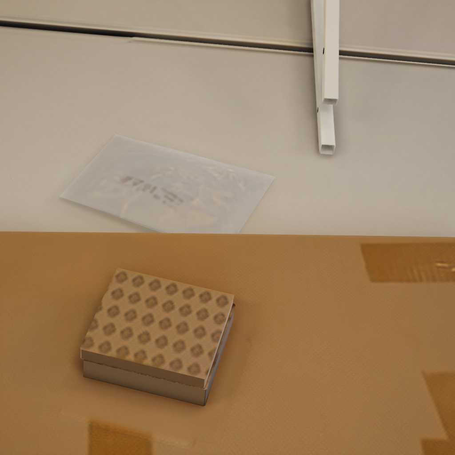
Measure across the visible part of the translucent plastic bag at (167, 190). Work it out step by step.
Actual span ~ 17.6 cm
Endpoints: (84, 168), (251, 213)
Apparent span = sqrt((251 - 84)**2 + (213 - 168)**2) = 173 px
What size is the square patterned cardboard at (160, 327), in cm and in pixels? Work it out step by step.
Actual span ~ 10.7 cm
Endpoints: (96, 312), (220, 342)
Apparent span = sqrt((220 - 96)**2 + (342 - 312)**2) = 128 px
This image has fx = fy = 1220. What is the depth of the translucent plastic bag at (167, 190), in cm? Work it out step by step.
Depth = focal length * actual span / apparent span = 1220 * 17.6 / 173 = 124.1 cm
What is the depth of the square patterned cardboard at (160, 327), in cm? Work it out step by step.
Depth = focal length * actual span / apparent span = 1220 * 10.7 / 128 = 102.0 cm
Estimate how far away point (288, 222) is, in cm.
122.3
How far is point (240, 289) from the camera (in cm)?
110.0
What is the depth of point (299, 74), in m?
1.37
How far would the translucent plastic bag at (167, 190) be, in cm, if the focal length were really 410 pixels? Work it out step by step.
Depth = focal length * actual span / apparent span = 410 * 17.6 / 173 = 41.7 cm
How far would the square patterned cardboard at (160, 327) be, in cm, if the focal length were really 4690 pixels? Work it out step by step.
Depth = focal length * actual span / apparent span = 4690 * 10.7 / 128 = 392.1 cm
